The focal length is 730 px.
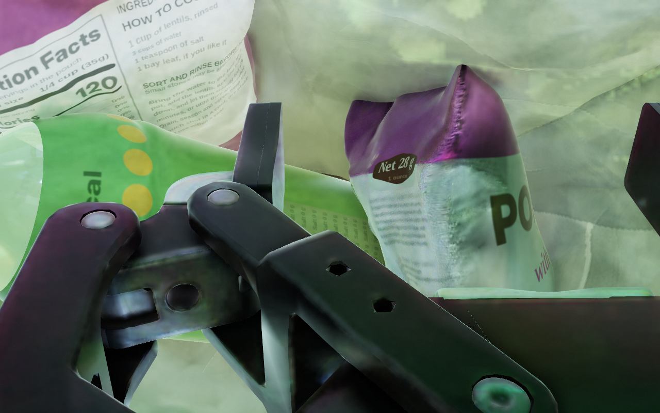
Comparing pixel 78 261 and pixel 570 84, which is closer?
pixel 78 261

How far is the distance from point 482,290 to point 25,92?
0.145 meters

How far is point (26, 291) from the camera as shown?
95mm

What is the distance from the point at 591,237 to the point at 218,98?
13.0 cm

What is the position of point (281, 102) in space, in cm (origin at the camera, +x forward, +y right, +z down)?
(15.2, -1.0, -2.1)

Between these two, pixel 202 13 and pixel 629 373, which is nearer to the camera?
pixel 629 373

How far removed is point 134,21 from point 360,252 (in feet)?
0.404

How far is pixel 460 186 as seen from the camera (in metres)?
0.201

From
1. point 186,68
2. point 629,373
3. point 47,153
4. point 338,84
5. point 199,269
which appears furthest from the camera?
point 338,84

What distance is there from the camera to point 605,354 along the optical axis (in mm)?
89

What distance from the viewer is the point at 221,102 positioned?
0.840 feet

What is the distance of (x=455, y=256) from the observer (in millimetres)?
205

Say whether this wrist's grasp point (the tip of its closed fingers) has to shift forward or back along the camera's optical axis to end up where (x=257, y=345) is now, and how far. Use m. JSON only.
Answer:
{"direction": "back", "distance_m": 0.051}

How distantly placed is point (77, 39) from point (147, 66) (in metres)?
0.027

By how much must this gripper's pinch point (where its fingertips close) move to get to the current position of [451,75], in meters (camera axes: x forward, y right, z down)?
(0.043, 0.007, -0.019)

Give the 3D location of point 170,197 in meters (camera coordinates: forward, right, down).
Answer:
(0.125, -0.027, -0.001)

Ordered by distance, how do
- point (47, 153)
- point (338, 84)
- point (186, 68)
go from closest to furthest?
point (47, 153), point (186, 68), point (338, 84)

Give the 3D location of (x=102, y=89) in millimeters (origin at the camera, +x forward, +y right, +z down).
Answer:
(210, -65, -34)

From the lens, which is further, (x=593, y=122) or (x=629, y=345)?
(x=593, y=122)

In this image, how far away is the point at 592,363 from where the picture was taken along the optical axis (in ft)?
0.287

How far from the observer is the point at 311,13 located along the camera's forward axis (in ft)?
0.661

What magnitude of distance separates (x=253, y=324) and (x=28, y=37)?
0.102 m

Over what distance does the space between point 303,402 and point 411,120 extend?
0.427ft

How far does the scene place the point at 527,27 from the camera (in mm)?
173

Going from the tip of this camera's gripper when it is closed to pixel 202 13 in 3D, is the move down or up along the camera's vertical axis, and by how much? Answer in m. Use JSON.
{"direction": "up", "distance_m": 0.034}

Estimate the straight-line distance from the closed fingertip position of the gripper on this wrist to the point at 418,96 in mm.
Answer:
62

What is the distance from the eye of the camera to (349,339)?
0.277 feet
